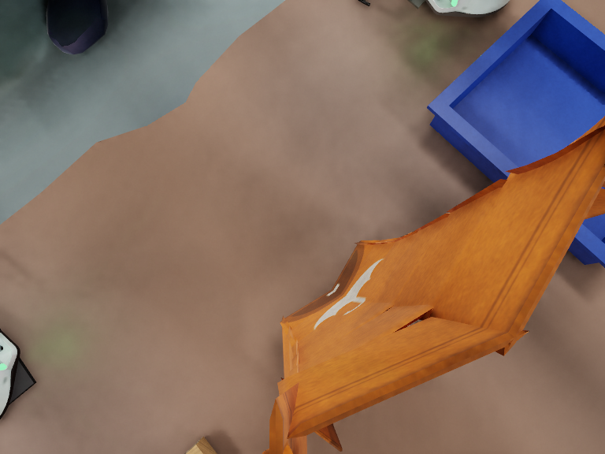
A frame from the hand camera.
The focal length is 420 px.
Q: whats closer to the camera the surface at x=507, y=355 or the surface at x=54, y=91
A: I'd say the surface at x=507, y=355.
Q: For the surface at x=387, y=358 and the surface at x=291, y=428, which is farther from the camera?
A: The surface at x=387, y=358 is farther.
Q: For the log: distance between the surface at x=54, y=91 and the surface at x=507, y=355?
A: Roughly 166.8 cm in a straight line.
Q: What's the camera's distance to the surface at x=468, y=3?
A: Depth: 70.1 cm.
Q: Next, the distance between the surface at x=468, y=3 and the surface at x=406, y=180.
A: Estimated: 31.6 cm.
